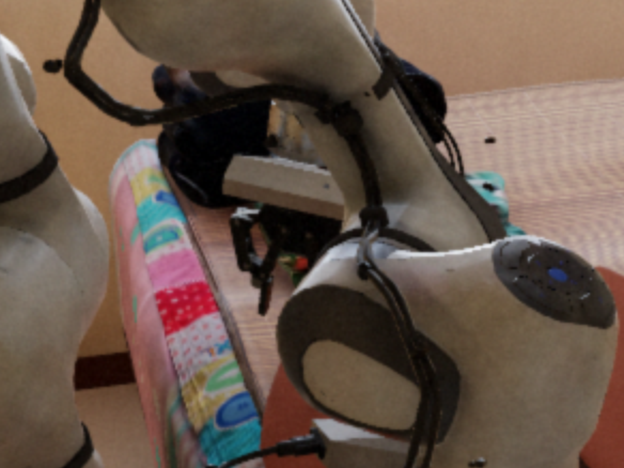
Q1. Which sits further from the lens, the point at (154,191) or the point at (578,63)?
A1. the point at (578,63)

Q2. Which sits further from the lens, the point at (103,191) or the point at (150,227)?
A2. the point at (103,191)

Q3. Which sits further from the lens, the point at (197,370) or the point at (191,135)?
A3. the point at (191,135)

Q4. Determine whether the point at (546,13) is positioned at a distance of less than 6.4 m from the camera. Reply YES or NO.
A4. YES

